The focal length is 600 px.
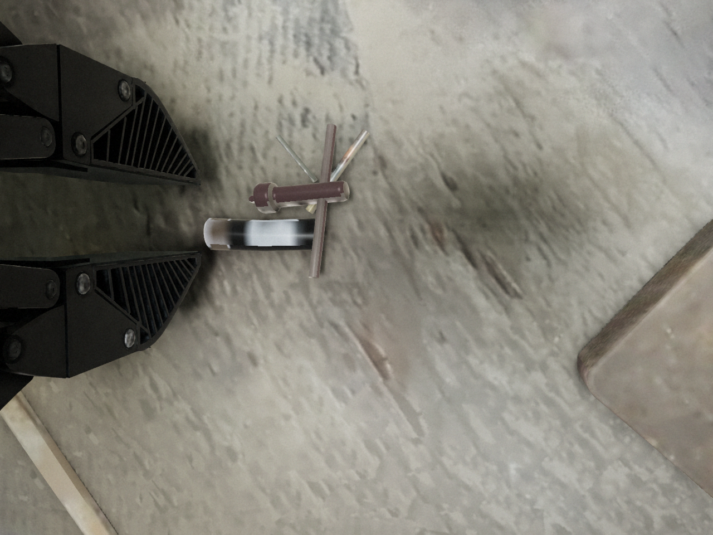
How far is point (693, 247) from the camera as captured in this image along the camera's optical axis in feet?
0.624

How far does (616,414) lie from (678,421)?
1.8 centimetres

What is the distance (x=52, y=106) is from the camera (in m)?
0.122

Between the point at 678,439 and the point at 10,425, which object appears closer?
the point at 678,439

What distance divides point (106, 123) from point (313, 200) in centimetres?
7.8

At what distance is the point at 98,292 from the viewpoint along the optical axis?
5.46 inches

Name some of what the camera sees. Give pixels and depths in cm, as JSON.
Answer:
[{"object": "long thin tan strip", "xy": [90, 519], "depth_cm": 23.3}, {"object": "shiny metal rod", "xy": [344, 162], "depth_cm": 20.9}, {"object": "battery", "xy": [230, 229], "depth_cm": 20.9}]

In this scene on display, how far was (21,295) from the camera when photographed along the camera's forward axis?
4.43 inches

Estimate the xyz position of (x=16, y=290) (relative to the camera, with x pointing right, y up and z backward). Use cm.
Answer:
(-6.3, -0.4, -11.1)

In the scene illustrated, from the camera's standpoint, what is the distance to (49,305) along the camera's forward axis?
0.122 metres

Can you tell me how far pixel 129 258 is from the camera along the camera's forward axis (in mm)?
153

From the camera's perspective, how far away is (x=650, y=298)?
188 mm

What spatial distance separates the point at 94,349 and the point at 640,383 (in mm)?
155

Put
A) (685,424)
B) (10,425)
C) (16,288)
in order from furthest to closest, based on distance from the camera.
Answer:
(10,425), (685,424), (16,288)

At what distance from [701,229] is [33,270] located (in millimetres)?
193

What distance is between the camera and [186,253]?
0.184 meters

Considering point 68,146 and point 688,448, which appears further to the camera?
point 688,448

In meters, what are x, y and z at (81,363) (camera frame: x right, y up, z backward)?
(-0.061, -0.021, -0.132)
